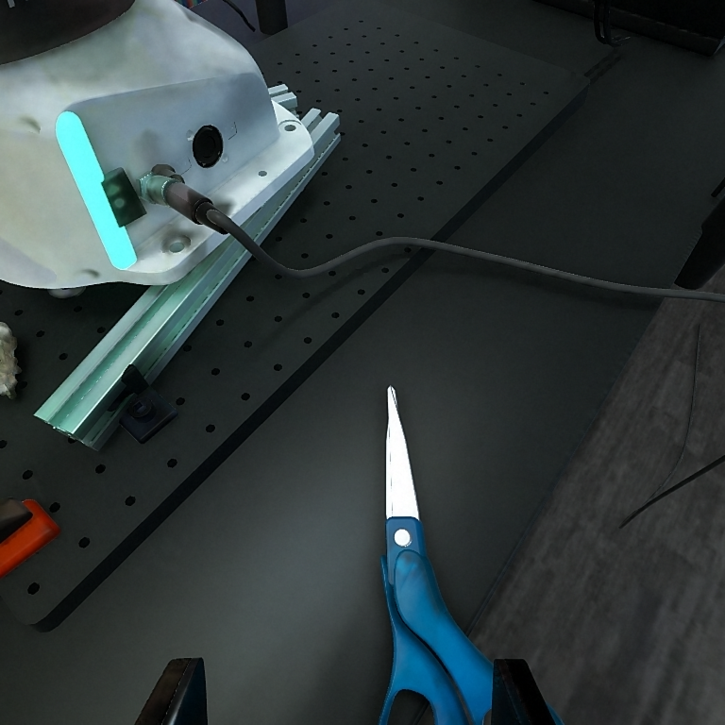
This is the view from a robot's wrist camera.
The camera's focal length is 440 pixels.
nearer the camera? the blue scissors at 422,613 or point 0,243
Answer:
The blue scissors at 422,613 is closest.
Give me the depth of point 540,498.
Answer:
Roughly 23.5 cm from the viewpoint.
How far back from the lens is point 538,311?
Answer:
Around 30.3 cm.
Can you tell how far point 717,30 is from the camera?
Answer:
Maybe 48.0 cm.
